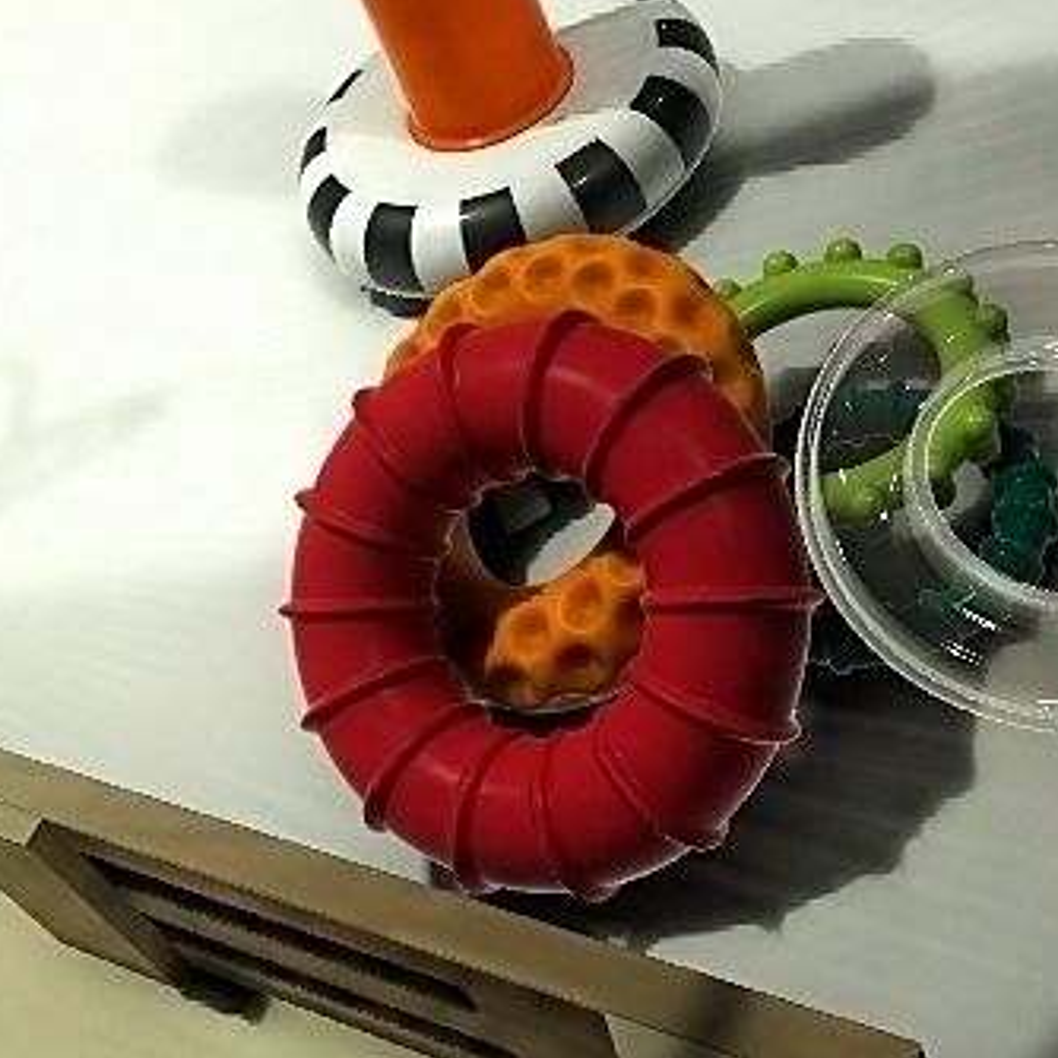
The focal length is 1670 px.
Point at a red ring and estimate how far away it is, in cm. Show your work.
Pixel: (359, 546)
Edges: (513, 889), (592, 317)
Apparent size = sqrt((592 - 513)^2 + (889 - 317)^2) = 577 px
Actual size ≈ 9.1 cm
Distance = focal length * actual size / apparent size = 1670 * 9.1 / 577 = 26.3 cm
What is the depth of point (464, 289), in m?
0.312
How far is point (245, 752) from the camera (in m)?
0.325
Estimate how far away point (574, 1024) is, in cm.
21.3
